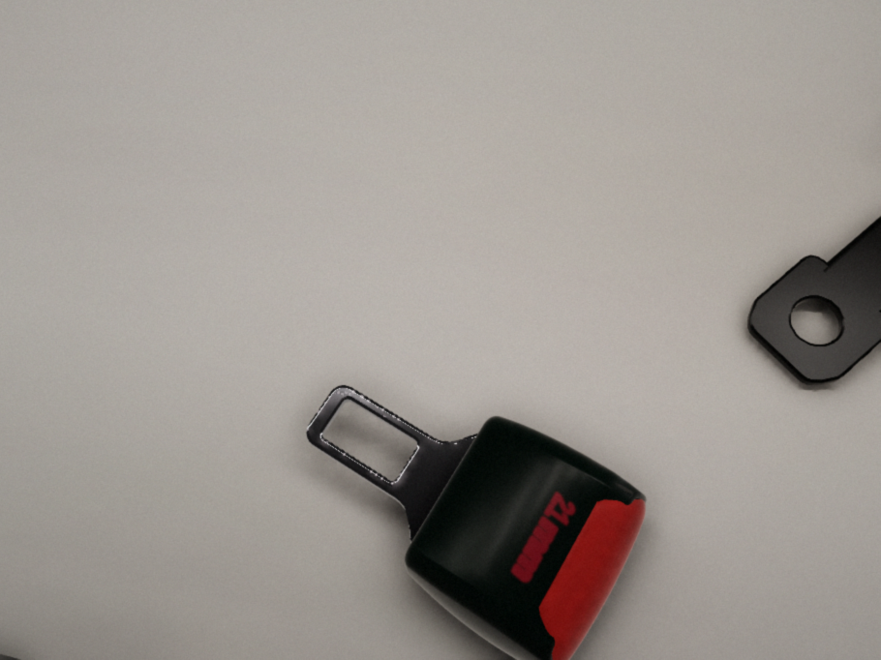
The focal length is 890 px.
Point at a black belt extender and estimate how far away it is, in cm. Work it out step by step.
Pixel: (515, 576)
Edge pixels: (317, 410), (609, 593)
Apparent span = √((609 − 317)² + (593 − 410)²) = 345 px
Physical span ≈ 8.7 cm
Depth = focal length × physical span ÷ apparent span = 890 × 8.7 ÷ 345 = 22.4 cm
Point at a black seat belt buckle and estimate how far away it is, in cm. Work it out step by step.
Pixel: (845, 276)
Edge pixels: (801, 259), (877, 345)
Apparent span = √((877 − 801)² + (345 − 259)²) = 115 px
Physical span ≈ 3.1 cm
Depth = focal length × physical span ÷ apparent span = 890 × 3.1 ÷ 115 = 24.0 cm
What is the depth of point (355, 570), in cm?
24.0
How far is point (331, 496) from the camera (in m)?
0.248
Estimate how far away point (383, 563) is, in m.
0.240
